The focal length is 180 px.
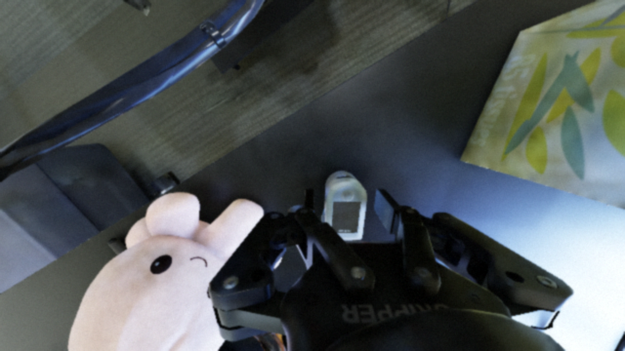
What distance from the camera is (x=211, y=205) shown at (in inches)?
7.79

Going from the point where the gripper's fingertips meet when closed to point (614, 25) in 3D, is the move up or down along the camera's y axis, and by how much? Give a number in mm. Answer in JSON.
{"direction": "up", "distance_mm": 101}

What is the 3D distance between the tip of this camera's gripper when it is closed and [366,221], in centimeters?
5.6

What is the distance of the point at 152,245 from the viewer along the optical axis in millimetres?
146

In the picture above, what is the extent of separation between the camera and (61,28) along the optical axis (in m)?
0.744

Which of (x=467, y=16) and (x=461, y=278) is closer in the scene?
(x=461, y=278)

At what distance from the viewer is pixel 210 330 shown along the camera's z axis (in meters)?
0.132

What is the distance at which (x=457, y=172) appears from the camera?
0.188m

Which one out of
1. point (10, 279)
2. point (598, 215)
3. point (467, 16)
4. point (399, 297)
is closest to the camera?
point (399, 297)

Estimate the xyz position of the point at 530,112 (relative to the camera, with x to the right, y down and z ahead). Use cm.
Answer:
(15.4, -4.5, 13.0)

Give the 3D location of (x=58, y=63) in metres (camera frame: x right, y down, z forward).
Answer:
(-1.082, -0.476, 0.783)

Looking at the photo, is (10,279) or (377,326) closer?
(377,326)

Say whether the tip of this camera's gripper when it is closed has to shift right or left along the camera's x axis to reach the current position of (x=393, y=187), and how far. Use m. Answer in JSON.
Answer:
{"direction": "right", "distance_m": 0.055}

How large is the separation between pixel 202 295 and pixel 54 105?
53.52 inches

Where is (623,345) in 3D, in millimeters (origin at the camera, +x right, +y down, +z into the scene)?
(459, 251, 271)

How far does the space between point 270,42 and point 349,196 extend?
33.86 inches

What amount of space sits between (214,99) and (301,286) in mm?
961

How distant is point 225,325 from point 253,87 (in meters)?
0.903

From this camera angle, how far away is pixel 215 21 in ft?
0.224

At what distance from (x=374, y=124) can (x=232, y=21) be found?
0.445 feet

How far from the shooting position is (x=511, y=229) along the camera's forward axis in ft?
0.693

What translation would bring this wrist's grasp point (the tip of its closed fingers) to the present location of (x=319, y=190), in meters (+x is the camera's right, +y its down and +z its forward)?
(-0.021, -0.004, 0.021)

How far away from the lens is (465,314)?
3.8 centimetres

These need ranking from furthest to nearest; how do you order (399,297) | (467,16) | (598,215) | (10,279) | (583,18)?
(10,279)
(598,215)
(467,16)
(583,18)
(399,297)

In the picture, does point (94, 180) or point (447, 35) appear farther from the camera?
point (94, 180)

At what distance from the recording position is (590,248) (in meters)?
0.221

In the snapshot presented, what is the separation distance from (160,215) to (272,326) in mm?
146
